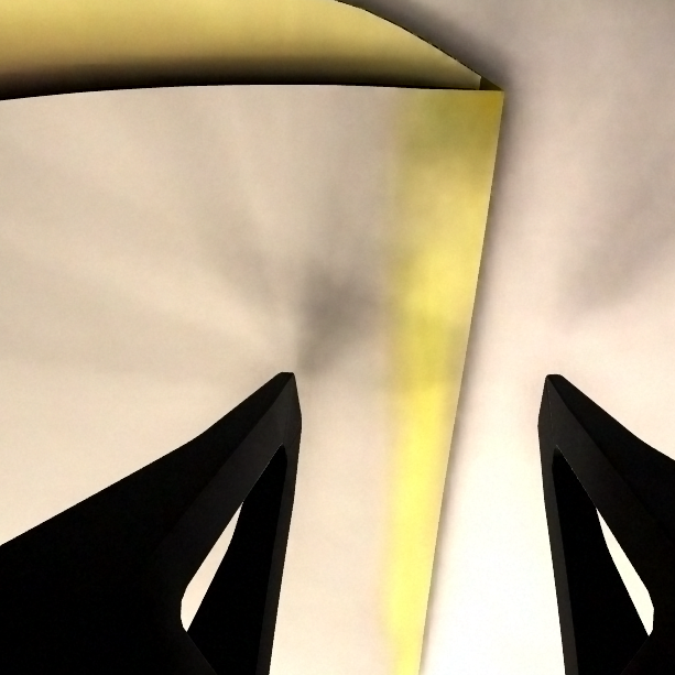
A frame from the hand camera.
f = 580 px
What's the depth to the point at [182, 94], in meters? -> I'd say 0.092 m.
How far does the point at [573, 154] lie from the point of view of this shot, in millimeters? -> 97 mm, roughly.
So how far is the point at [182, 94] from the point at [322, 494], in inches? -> Around 4.0 in, point to point.
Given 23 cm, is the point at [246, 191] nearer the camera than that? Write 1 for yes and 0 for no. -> 1
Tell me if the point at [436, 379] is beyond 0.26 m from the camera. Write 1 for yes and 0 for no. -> 0
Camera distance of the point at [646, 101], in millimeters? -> I'd estimate 88 mm.
